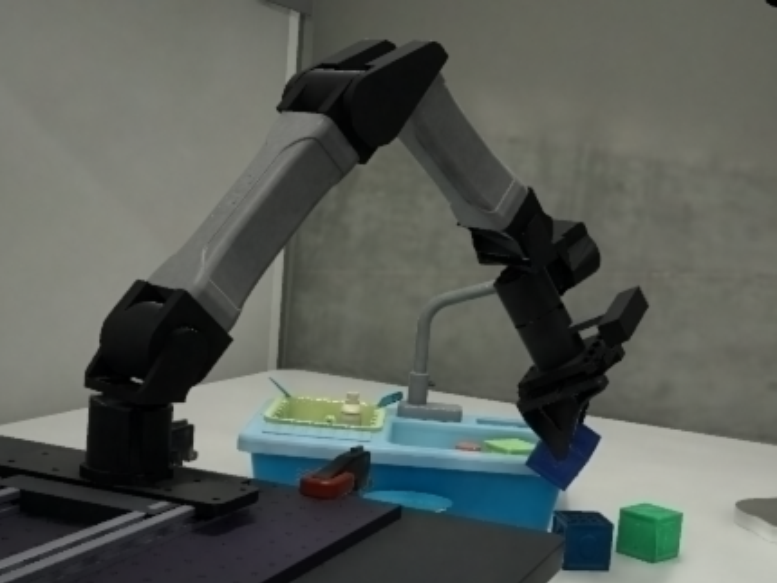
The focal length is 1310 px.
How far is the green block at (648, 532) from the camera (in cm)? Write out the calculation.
Actual size ~ 7.4 cm
Edges: (618, 529), (681, 537)
Size in the image = sqrt((681 - 618)**2 + (537 - 529)**2) = 64 px
Depth = focal length * actual size / size in the image = 1310 * 7.4 / 64 = 151.5 cm
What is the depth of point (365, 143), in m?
1.105
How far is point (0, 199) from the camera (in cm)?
175.2
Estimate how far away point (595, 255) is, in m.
1.399
